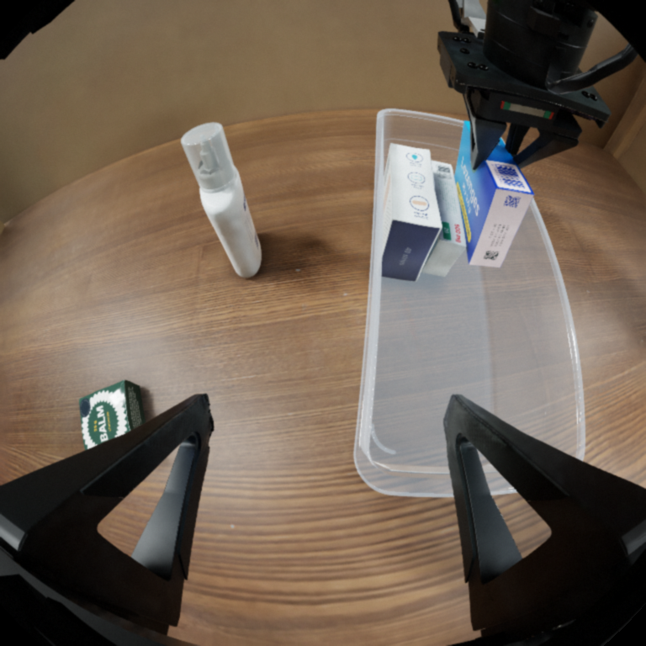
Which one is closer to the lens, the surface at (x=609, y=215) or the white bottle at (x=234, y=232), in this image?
white bottle at (x=234, y=232)
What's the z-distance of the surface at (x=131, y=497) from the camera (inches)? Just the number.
7.4
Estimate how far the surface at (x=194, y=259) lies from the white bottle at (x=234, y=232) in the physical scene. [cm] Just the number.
10.2
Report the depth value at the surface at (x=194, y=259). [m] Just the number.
0.287
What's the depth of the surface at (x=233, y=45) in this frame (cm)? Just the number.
28.0
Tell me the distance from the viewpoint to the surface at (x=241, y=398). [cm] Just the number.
22.6
